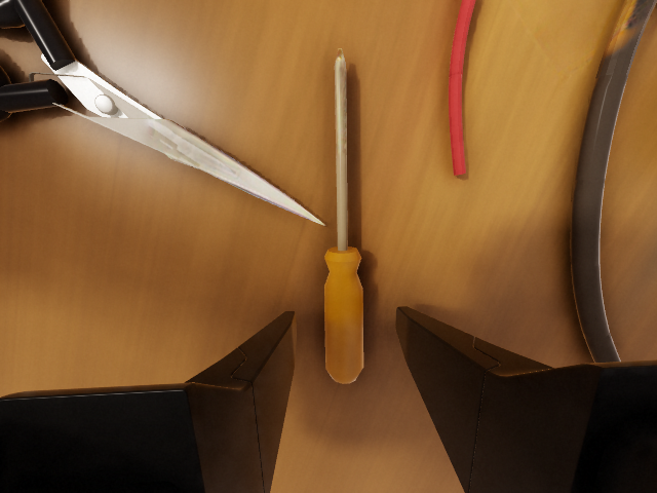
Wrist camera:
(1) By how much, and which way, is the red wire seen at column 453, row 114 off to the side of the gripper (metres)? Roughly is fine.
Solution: Right: 0.04m
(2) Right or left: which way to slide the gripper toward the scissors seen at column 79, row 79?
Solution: Left
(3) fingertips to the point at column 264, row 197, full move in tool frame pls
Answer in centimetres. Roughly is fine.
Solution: Left: 3cm, up: 5cm, forward: 1cm
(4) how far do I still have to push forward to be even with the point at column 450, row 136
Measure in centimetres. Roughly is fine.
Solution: 1cm
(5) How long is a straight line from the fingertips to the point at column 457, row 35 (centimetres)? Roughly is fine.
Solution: 11cm
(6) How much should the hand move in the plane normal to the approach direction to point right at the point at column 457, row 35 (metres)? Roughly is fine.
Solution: Right: 0.04m, up: 0.10m
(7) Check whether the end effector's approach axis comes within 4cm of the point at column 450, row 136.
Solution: No
